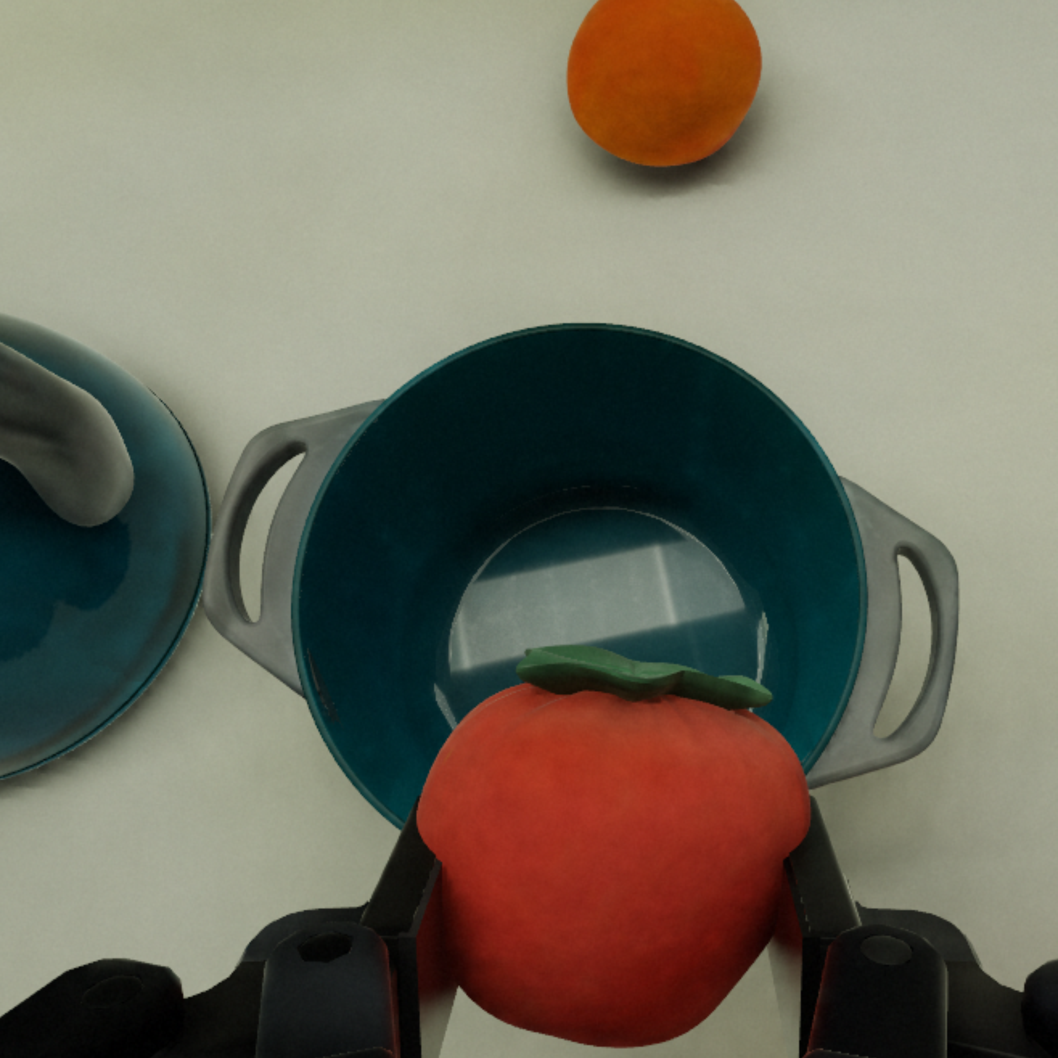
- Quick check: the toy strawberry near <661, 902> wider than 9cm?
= Nope.
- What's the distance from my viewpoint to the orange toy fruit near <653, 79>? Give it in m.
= 0.302
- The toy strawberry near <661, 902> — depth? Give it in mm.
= 125
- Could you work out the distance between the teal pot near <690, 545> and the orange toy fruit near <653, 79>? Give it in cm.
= 13.0
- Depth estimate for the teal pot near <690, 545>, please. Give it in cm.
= 29.9
